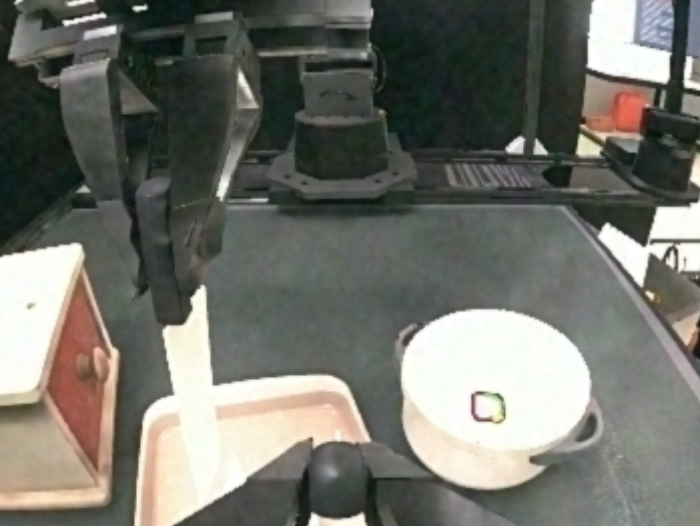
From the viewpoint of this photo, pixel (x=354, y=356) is 359 mm away.
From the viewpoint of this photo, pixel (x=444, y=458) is 240 mm away.
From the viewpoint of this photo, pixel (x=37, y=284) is 243 mm away.
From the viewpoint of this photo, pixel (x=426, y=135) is 796 mm away.
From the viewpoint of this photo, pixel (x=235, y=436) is 286 mm away.
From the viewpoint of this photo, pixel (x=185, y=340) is 173 mm away.
